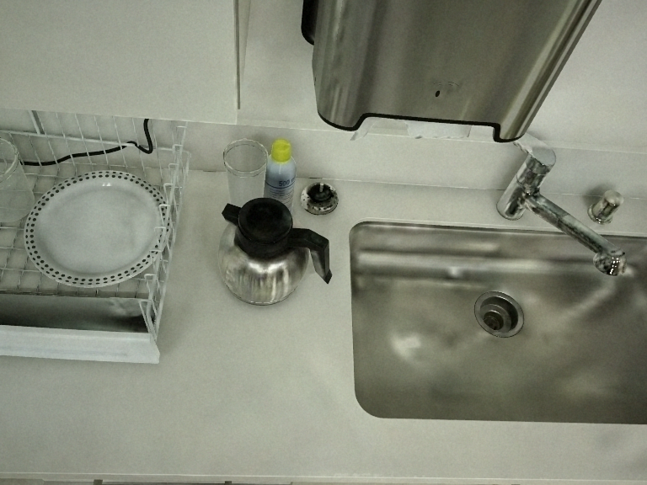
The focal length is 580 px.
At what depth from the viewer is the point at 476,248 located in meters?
1.315

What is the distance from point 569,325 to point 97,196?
3.425ft

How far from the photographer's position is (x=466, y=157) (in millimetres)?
1226

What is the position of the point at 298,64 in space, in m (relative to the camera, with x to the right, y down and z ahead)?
(-0.044, -0.317, 1.039)

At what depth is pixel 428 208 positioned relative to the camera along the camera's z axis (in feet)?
4.162

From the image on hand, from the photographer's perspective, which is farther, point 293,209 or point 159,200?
point 293,209

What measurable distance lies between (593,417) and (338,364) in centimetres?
56.0

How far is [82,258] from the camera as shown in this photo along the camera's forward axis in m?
1.062

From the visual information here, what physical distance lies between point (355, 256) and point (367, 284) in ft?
0.227

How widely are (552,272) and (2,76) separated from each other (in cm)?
118.3

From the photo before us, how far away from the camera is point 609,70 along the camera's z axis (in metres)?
1.055

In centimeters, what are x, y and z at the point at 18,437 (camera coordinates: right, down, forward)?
(-48.4, 31.0, 92.9)

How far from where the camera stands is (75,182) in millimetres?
1137

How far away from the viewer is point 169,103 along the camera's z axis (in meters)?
0.676

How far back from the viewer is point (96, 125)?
3.631 ft

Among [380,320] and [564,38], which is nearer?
[564,38]

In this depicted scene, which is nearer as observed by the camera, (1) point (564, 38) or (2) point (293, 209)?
(1) point (564, 38)
